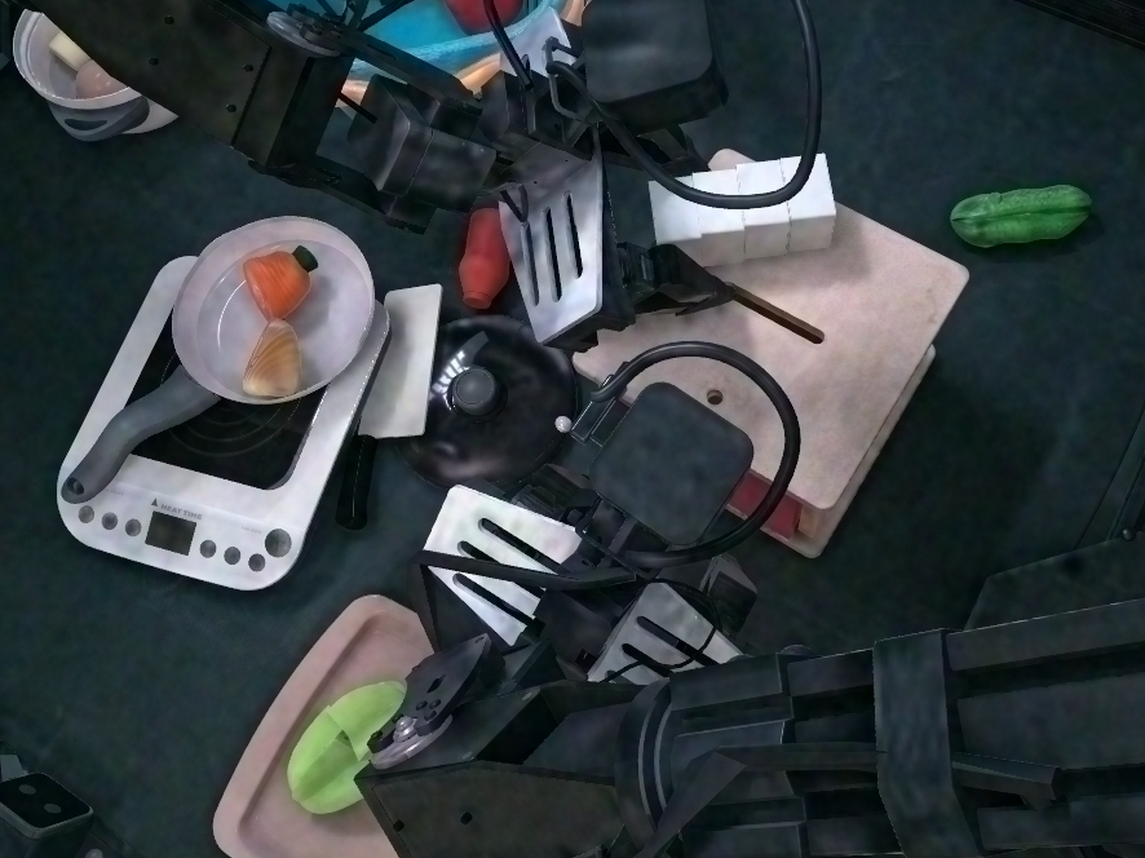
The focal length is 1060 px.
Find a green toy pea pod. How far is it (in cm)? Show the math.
Location: (1022, 219)
Opposite edges: (951, 224), (1090, 207)
Size in pixels = √((1090 − 951)² + (224 − 207)²) = 140 px
Physical size ≈ 8.5 cm
Distance = focal length × physical size ÷ size in pixels = 1060 × 8.5 ÷ 140 = 64.4 cm
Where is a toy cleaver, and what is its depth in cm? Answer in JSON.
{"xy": [392, 388], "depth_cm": 63.3}
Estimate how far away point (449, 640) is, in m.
0.39
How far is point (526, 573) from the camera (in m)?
0.37
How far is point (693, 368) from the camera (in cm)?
52.4
